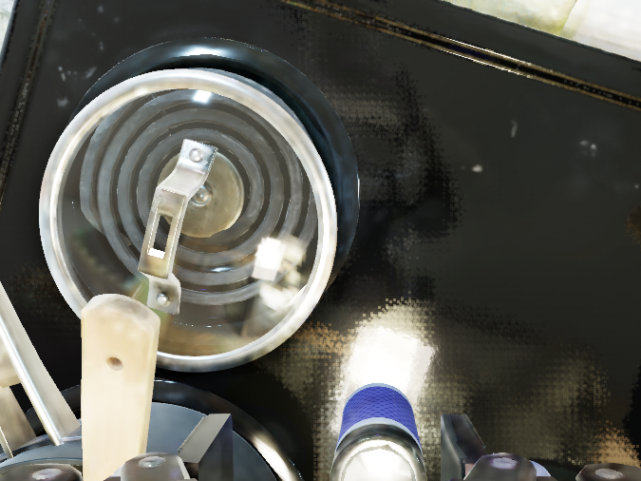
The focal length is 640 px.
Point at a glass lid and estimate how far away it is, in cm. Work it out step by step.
Pixel: (224, 250)
Opposite edges: (59, 137), (319, 298)
Size in the image = √((319 - 59)² + (298 - 137)²) = 306 px
Physical size ≈ 17.6 cm
Distance from the camera = focal length · physical size / size in the image = 640 · 17.6 / 306 = 36.8 cm
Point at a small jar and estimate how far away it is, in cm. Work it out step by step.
Pixel: (393, 409)
Opposite edges: (342, 419), (414, 419)
Size in the image = 414 - 342 = 72 px
Physical size ≈ 4.0 cm
Distance from the camera = focal length · physical size / size in the image = 640 · 4.0 / 72 = 35.6 cm
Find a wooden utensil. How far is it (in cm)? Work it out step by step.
Pixel: (107, 375)
Opposite edges: (81, 389), (152, 389)
Size in the image = 152 - 81 = 71 px
Physical size ≈ 2.5 cm
Distance from the camera = focal length · physical size / size in the image = 640 · 2.5 / 71 = 22.5 cm
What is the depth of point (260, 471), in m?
0.36
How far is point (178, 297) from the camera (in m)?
0.37
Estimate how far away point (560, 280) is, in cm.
38.7
